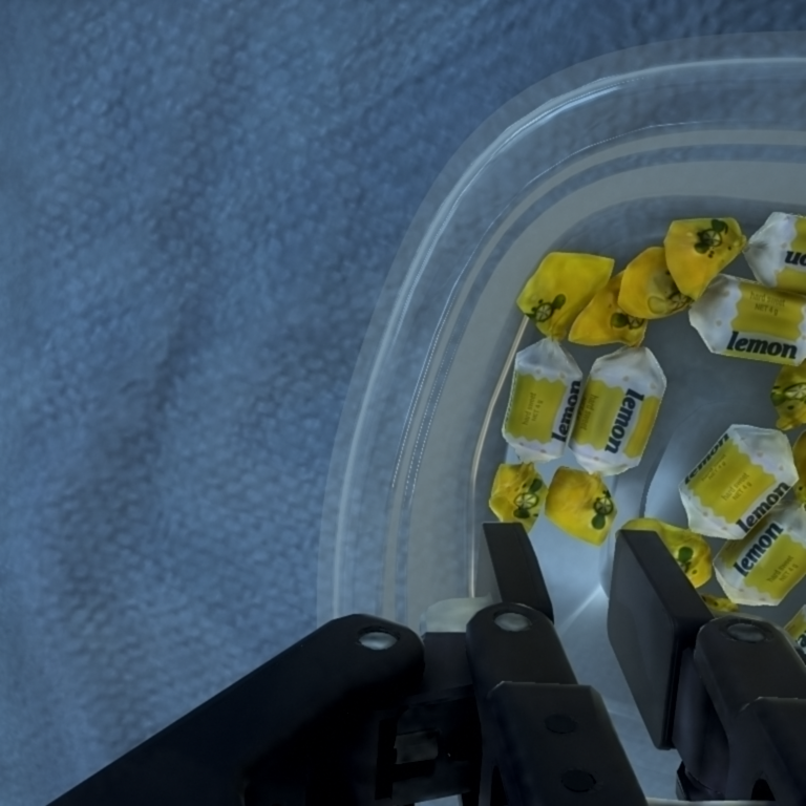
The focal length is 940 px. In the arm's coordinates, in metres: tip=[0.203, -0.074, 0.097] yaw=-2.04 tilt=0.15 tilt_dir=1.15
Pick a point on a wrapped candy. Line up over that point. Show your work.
Wrapped candy: at (549, 294)
Spot straight below the gripper: (564, 511)
Offset right in the picture ≈ -0.007 m
Offset up in the picture ≈ 0.046 m
Picture right, in the arm's axes = (cos(yaw), sin(yaw)) = (cos(-2.04), sin(-2.04)) = (-0.452, -0.892)
Picture up, in the arm's axes = (-sin(yaw), cos(yaw)) = (0.892, -0.452)
Move = offset right × picture right + offset up × picture up = -0.007 × (-0.452, -0.892) + 0.046 × (0.892, -0.452) = (0.044, -0.015) m
Target = tip + move = (0.203, -0.074) + (0.044, -0.015) = (0.247, -0.089) m
Distance to move = √(0.044² + (-0.015)²) = 0.046 m
Lined up already (within 0.02 m)? 0.046 ≥ 0.02, so no
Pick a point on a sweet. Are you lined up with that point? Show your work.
Sweet: at (631, 384)
Spot straight below the gripper: (564, 511)
Offset right in the picture ≈ 0.011 m
Offset up in the picture ≈ 0.030 m
Picture right, in the arm's axes = (cos(yaw), sin(yaw)) = (cos(-2.04), sin(-2.04)) = (-0.452, -0.892)
Picture up, in the arm's axes = (-sin(yaw), cos(yaw)) = (0.892, -0.452)
Move = offset right × picture right + offset up × picture up = 0.011 × (-0.452, -0.892) + 0.030 × (0.892, -0.452) = (0.022, -0.023) m
Target = tip + move = (0.203, -0.074) + (0.022, -0.023) = (0.225, -0.097) m
Distance to move = √(0.022² + (-0.023)²) = 0.032 m
Lined up (within 0.02 m)? 0.032 ≥ 0.02, so no
